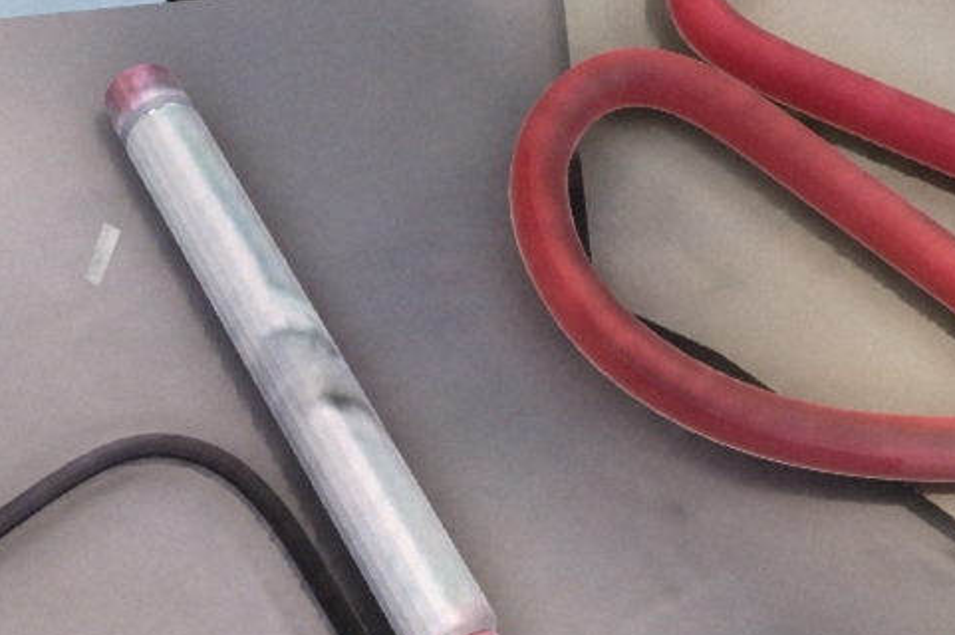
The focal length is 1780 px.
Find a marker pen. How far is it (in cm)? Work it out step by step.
Location: (354, 443)
Opposite edges: (327, 510), (406, 465)
Span in pixels = √((406 − 327)² + (510 − 465)²) = 91 px
True span ≈ 1.2 cm
Distance = focal length × true span ÷ span in pixels = 1780 × 1.2 ÷ 91 = 23.5 cm
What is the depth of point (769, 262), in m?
0.258
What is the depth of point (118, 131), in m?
0.260
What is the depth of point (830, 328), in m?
0.252
